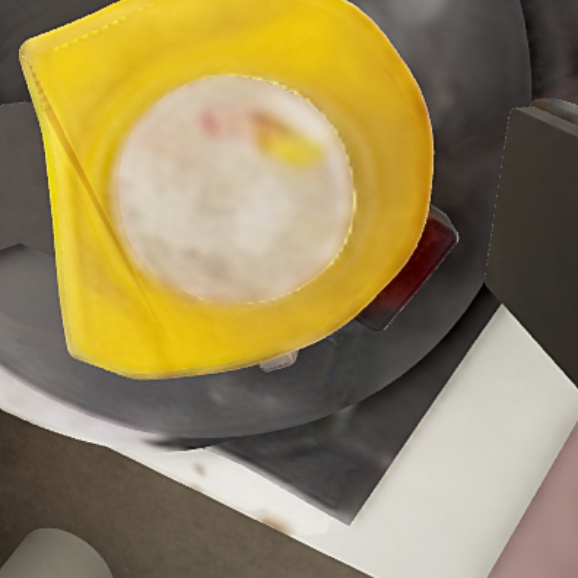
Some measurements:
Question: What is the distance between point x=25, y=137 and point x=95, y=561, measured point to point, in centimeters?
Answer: About 155.8 centimeters apart.

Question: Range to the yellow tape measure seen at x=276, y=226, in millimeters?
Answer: Around 127 millimeters.

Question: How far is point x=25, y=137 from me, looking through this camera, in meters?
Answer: 0.170 meters, roughly.

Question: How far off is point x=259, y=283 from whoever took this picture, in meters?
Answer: It's about 0.133 meters away.

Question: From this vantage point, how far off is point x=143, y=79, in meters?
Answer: About 0.116 meters.

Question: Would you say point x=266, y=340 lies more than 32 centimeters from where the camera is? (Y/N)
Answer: N.

